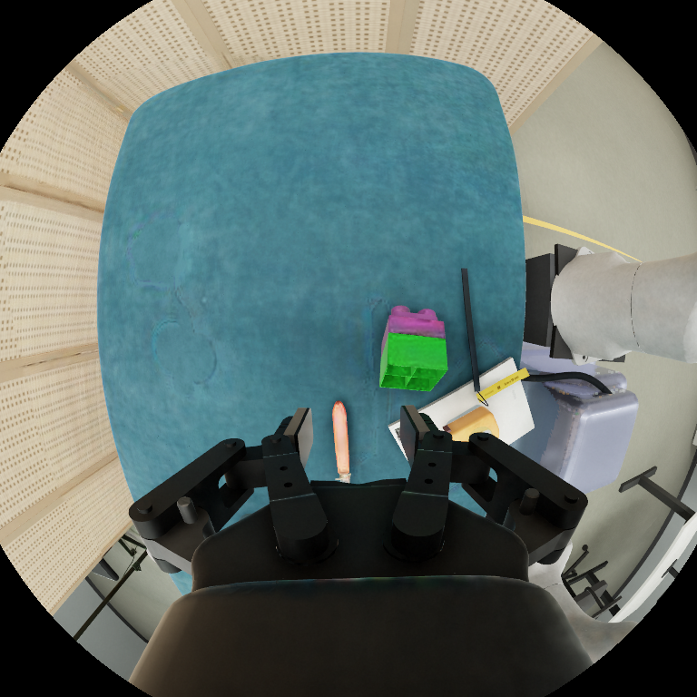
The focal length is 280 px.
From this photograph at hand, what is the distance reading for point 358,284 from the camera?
332 mm

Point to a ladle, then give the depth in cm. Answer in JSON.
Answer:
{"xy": [343, 477], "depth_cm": 33.4}

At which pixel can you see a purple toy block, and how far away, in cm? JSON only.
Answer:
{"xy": [434, 327], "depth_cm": 28.1}

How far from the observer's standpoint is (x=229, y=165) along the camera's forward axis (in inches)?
12.31

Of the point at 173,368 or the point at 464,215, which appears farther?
the point at 173,368

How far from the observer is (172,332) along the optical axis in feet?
1.148

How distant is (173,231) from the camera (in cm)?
32.9

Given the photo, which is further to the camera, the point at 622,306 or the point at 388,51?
the point at 388,51

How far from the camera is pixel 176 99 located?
11.43 inches

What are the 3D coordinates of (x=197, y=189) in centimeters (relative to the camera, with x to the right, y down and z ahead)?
(-22.4, -23.7, 31.9)

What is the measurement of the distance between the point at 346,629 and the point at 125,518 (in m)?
1.732

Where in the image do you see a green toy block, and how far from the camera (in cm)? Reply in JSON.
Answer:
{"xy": [406, 353], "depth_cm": 26.5}

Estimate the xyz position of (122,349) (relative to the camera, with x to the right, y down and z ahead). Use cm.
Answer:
(-38.5, 0.2, 35.8)

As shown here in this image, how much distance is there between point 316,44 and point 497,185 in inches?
26.77

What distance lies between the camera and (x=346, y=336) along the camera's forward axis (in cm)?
34.1

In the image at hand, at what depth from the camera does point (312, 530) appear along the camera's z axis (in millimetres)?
49

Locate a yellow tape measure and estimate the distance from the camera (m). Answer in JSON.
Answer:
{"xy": [505, 382], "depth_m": 0.327}

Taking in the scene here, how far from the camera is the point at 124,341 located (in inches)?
14.02

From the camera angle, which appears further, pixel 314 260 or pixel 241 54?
pixel 241 54

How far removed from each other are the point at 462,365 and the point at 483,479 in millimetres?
264

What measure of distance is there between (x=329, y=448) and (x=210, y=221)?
36.1 cm
